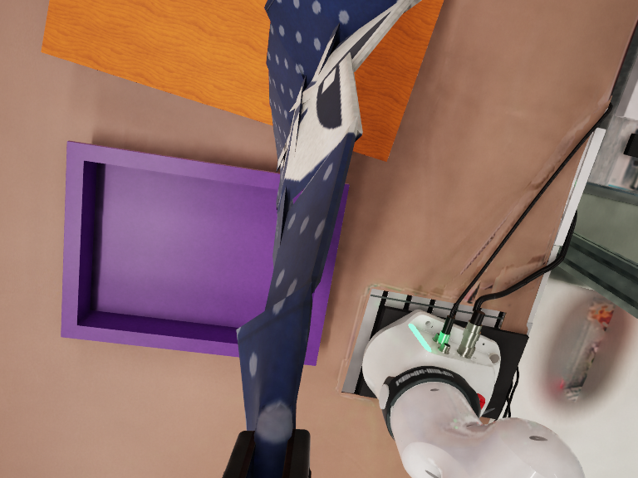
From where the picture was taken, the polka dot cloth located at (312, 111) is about 30 cm away.
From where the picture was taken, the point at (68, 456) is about 88 cm away.
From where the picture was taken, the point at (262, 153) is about 75 cm away.
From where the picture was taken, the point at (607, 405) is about 119 cm away.
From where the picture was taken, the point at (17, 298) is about 79 cm away.
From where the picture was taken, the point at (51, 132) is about 73 cm away.
